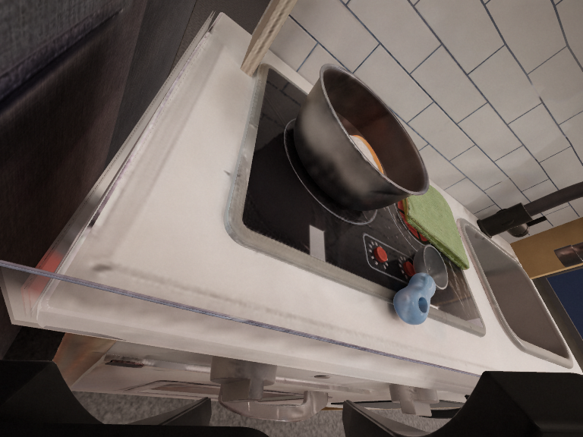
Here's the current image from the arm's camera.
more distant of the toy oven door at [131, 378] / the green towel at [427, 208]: The green towel
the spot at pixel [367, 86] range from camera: 23 cm
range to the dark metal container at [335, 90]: 23 cm
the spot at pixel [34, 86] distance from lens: 19 cm
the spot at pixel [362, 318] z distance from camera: 17 cm
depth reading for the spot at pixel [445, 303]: 24 cm
